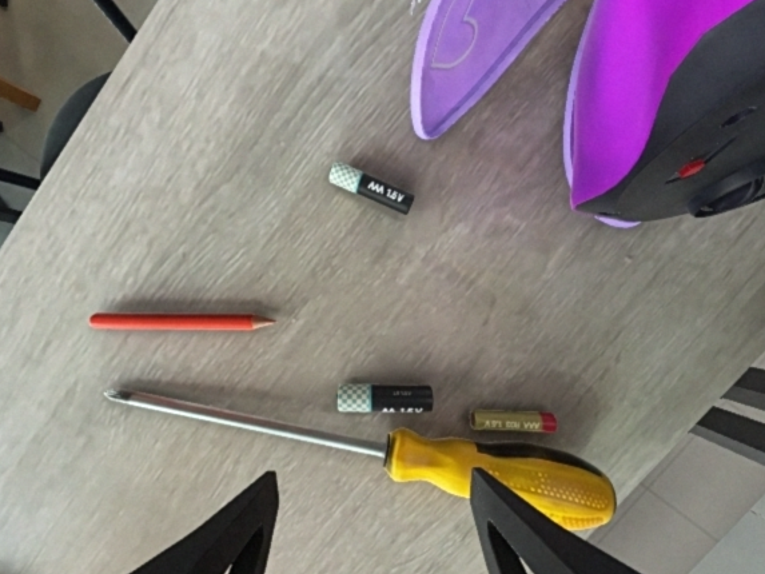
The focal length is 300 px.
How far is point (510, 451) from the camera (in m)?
0.144
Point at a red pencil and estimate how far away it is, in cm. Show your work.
Pixel: (228, 323)
Opposite edges: (89, 319), (276, 322)
Apparent size = √((276 − 89)² + (322 − 319)²) = 187 px
Real size ≈ 9.7 cm
Depth = focal length × real size ÷ apparent size = 300 × 9.7 ÷ 187 = 15.6 cm
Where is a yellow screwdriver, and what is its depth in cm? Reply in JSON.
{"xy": [573, 486], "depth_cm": 13.5}
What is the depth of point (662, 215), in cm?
13.1
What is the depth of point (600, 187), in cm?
10.5
